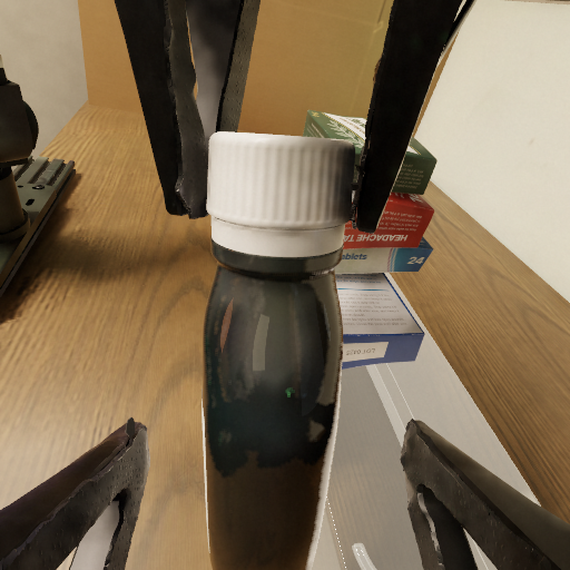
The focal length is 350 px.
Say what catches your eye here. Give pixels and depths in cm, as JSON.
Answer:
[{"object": "black bottle", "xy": [285, 375], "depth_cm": 6.8}]

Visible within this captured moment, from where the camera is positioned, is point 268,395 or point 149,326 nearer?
point 268,395

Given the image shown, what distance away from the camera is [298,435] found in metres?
0.068

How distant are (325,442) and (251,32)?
0.104 m

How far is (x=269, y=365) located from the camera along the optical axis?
0.068 meters

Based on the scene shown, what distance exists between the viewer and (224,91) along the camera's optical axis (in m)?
0.081

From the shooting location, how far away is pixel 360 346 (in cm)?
20.9

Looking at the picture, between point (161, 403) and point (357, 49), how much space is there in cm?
85.4

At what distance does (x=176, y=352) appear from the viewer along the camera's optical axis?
12.66 inches

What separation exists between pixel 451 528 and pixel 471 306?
465mm

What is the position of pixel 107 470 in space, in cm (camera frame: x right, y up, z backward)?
(-3.3, -3.5, -6.7)

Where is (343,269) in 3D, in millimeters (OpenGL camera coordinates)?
(39, 10, -237)

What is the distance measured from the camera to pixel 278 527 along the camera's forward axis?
0.075 meters

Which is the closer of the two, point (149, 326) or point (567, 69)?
point (149, 326)

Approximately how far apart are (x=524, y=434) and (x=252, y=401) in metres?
0.376

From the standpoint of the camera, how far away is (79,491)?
0.193ft

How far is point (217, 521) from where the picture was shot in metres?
0.079

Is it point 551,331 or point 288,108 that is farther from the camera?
point 288,108
